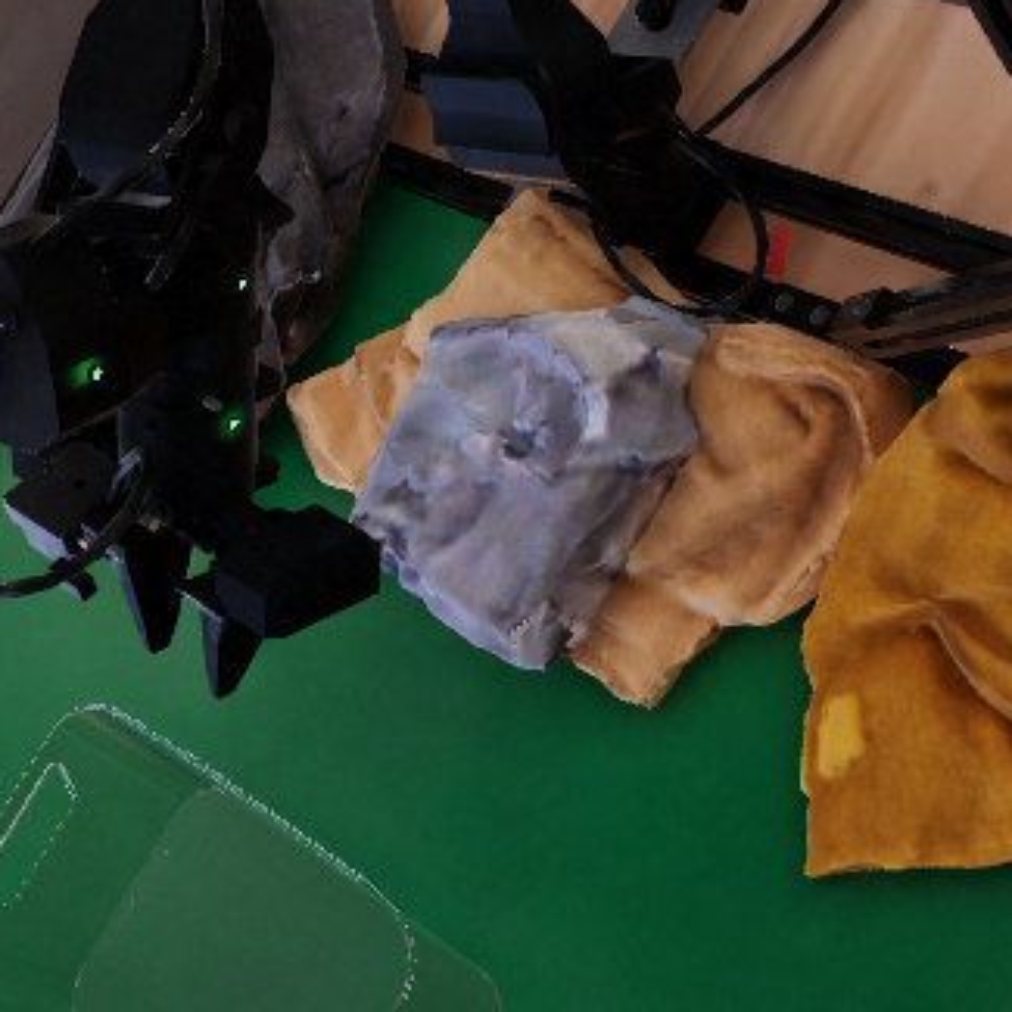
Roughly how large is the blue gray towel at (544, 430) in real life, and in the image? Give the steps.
True size ≈ 16.6 cm
Endpoints: (454, 630), (600, 308)
Size in the image = sqrt((600 - 454)^2 + (630 - 308)^2) = 354 px
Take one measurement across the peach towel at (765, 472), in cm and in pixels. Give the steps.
True size ≈ 17.0 cm
Endpoints: (675, 681), (822, 342)
Size in the image = sqrt((822 - 675)^2 + (681 - 342)^2) = 369 px
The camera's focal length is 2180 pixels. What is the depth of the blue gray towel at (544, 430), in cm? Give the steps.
Depth = focal length * true size / size in the image = 2180 * 16.6 / 354 = 102.2 cm
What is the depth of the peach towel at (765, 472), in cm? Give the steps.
Depth = focal length * true size / size in the image = 2180 * 17.0 / 369 = 100.4 cm
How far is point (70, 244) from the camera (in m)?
0.788
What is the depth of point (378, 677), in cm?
111.4
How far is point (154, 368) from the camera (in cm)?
81.8
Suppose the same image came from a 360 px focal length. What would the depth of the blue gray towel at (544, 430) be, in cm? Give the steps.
Depth = focal length * true size / size in the image = 360 * 16.6 / 354 = 16.9 cm
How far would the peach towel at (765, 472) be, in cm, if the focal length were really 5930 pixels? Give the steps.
Depth = focal length * true size / size in the image = 5930 * 17.0 / 369 = 273.2 cm
